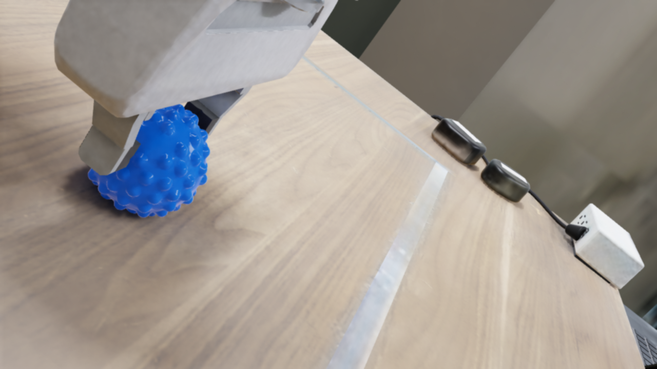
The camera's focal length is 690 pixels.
Looking through the camera, the white power box near (615, 262) is about 86.2 centimeters away.
Between the spot at pixel (534, 28) and the white power box near (615, 262), the distance is 129.2 centimeters.
The spot at pixel (175, 183) lies at roughly 33.9 centimeters from the camera.
Measured from the camera, the spot at pixel (19, 6) sits behind the spot at pixel (281, 59) by 8.8 centimeters.
Between the spot at pixel (539, 193) and the spot at pixel (395, 52), the distance is 61.7 centimeters.
Looking at the spot at pixel (279, 137) and the spot at pixel (534, 28), the one further back is the spot at pixel (534, 28).
The spot at pixel (539, 193) lies at roughly 211.1 centimeters from the camera.
The spot at pixel (395, 52) appears at a camera distance of 212.4 centimeters.
